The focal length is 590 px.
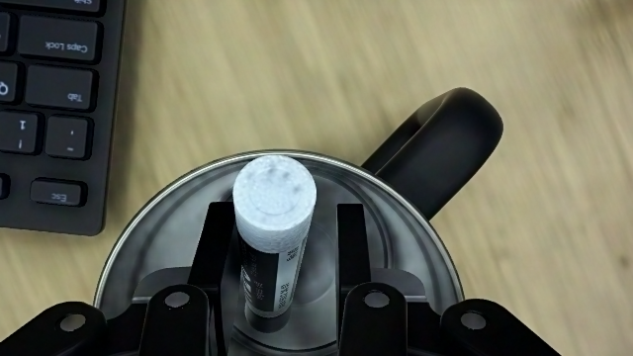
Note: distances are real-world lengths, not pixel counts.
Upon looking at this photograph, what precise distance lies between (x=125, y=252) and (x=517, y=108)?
0.176 meters

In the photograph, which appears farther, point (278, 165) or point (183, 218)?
point (183, 218)

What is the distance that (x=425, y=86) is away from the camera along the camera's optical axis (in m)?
0.249

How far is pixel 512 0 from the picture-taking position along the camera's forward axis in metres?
0.248

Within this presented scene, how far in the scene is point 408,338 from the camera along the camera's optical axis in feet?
0.378

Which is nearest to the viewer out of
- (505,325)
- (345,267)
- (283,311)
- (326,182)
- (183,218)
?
(505,325)

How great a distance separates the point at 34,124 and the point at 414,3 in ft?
0.523

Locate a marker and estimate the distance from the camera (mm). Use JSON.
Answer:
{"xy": [263, 236], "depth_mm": 130}

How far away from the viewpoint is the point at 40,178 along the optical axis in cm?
22.9

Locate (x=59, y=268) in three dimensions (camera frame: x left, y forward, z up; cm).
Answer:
(10.9, 25.2, -3.9)

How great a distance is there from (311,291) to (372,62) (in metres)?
0.098

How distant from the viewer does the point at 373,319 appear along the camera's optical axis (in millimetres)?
112

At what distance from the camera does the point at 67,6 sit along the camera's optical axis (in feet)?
0.736

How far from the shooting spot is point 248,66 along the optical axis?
0.817ft

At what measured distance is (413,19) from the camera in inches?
9.77

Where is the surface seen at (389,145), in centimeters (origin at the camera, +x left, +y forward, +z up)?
(-2.7, 22.2, 1.2)

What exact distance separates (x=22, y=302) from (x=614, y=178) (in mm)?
258

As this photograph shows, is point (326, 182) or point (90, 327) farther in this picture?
point (326, 182)
